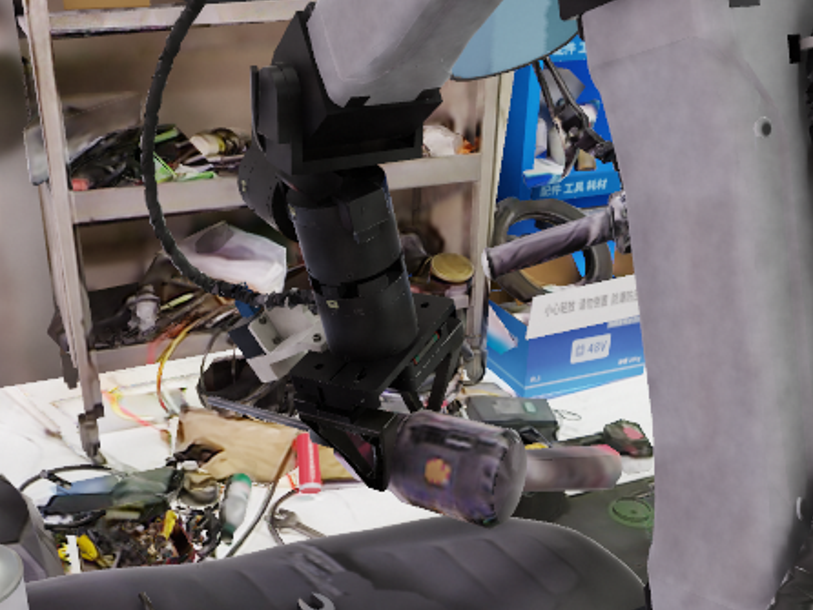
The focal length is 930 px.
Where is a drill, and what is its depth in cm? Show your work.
Position in the image: (452, 477)
Endpoints: (483, 527), (503, 428)
Size in the image = sqrt((503 - 483)^2 + (527 - 428)^2) = 101 px
Actual size: about 6.2 cm
Distance from the camera = focal length * actual size / size in the image = 930 * 6.2 / 101 = 57.1 cm
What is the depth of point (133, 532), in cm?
203.3
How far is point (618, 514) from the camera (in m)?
2.102
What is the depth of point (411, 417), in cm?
60.5
